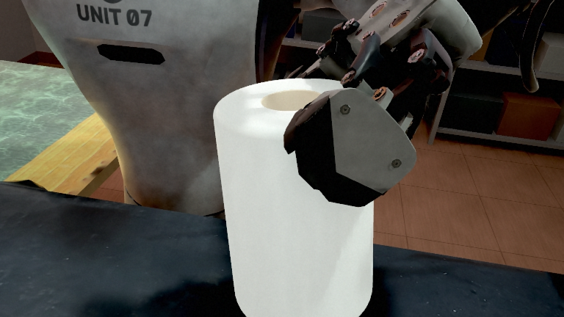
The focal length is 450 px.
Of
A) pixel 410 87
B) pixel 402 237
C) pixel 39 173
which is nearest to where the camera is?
pixel 410 87

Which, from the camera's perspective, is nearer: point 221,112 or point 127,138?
point 221,112

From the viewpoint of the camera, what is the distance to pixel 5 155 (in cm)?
96.3

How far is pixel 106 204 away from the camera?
0.565m

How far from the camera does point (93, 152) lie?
1.001 metres

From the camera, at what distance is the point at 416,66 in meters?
0.206

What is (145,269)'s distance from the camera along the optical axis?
481 mm

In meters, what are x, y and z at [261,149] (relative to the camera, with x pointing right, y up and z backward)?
(-0.011, 0.005, -0.241)

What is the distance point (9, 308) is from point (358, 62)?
410 millimetres

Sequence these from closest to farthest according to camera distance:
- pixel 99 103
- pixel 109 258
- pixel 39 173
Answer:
pixel 109 258
pixel 99 103
pixel 39 173

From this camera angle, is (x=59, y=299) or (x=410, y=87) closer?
(x=410, y=87)

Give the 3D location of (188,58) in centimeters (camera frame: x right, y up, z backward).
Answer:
(-9.3, 9.9, -44.2)

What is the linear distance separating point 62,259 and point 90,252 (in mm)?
29

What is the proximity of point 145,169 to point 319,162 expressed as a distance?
1.427ft

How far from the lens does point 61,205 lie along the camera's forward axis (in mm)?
557

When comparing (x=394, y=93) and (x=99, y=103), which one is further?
(x=99, y=103)

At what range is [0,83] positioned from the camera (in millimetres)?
1253

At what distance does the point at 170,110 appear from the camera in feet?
1.701

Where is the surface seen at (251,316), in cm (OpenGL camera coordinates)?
(-2.0, -10.5, -29.6)

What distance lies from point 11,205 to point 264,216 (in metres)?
0.436

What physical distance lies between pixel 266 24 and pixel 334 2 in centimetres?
7.2

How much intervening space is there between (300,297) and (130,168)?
416mm

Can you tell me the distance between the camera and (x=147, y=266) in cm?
48.5
